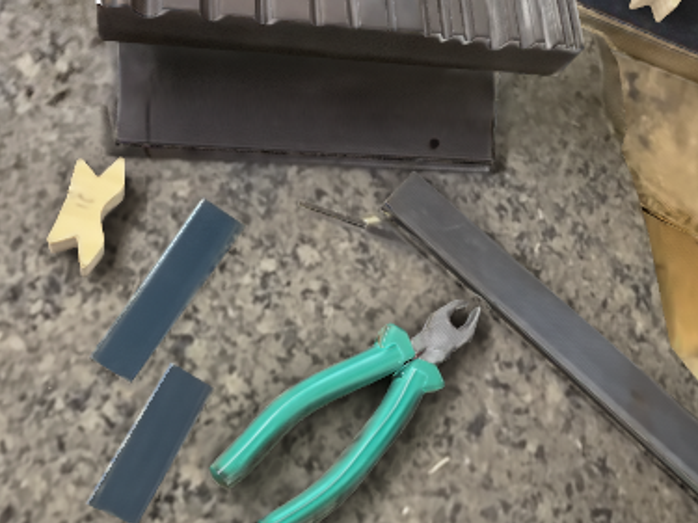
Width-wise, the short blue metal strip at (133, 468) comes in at 2.5 centimeters.
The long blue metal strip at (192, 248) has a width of 2.5 centimeters.
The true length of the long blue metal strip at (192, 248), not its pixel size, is 10.0 centimeters.
